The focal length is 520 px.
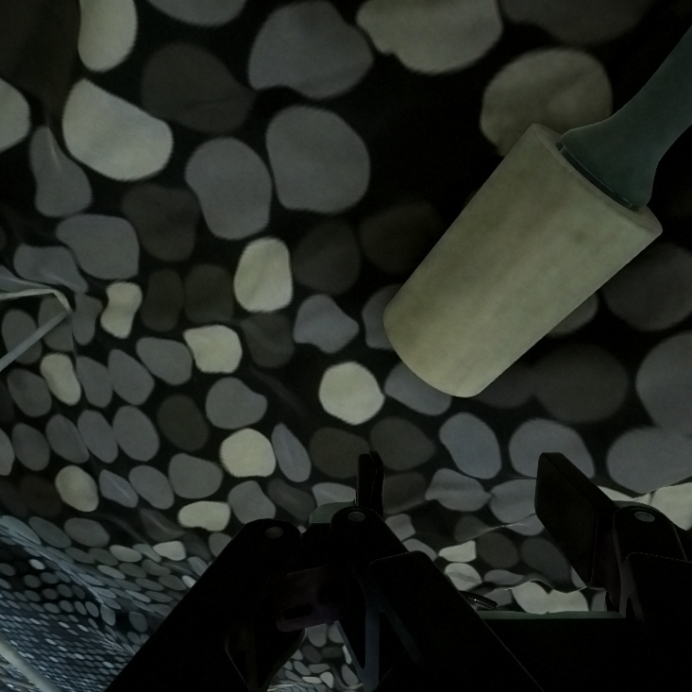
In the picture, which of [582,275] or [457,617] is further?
[582,275]

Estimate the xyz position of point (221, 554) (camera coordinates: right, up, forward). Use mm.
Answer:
(-25, -42, 104)

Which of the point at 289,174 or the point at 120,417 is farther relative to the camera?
the point at 120,417

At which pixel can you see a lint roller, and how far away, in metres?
[581, 193], 0.170 metres

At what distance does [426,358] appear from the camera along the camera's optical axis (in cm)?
22.4

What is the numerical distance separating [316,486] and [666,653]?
0.301 m

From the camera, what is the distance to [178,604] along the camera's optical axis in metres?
0.090

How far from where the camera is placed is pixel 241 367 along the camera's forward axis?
0.333 m

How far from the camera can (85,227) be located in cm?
30.8

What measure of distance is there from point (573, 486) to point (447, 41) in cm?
16.5

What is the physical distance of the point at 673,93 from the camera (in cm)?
16.8

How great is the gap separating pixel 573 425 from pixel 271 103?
0.667 feet

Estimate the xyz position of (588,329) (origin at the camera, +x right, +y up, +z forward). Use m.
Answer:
(0.107, 0.007, 0.229)

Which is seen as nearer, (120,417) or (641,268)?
(641,268)

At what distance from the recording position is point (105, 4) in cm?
21.2

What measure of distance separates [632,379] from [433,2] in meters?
0.171

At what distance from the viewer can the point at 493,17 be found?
0.184 meters

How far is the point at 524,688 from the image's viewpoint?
0.220 ft
